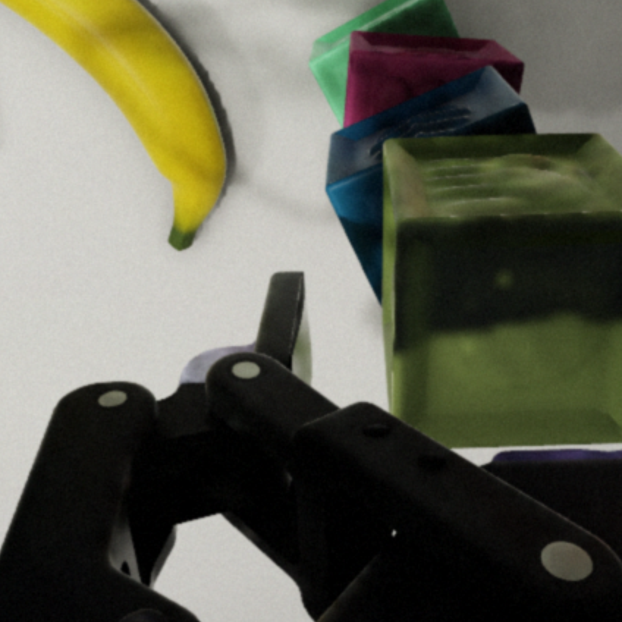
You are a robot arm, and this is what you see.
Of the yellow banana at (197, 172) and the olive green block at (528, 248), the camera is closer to the olive green block.
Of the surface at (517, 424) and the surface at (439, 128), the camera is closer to the surface at (517, 424).
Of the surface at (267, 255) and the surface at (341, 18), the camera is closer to the surface at (341, 18).
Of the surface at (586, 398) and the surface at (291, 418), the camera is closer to the surface at (291, 418).
